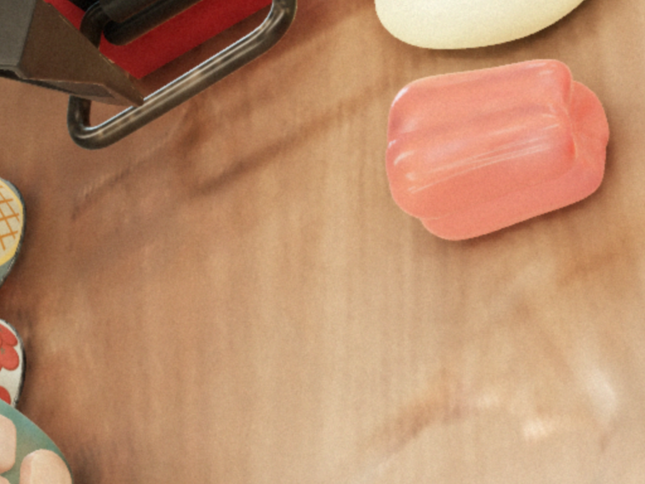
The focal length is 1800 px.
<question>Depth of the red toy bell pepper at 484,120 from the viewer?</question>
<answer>about 51.3 centimeters</answer>
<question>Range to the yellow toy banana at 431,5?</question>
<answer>about 57.0 centimeters</answer>
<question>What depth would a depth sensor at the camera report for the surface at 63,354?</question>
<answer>about 65.0 centimeters</answer>
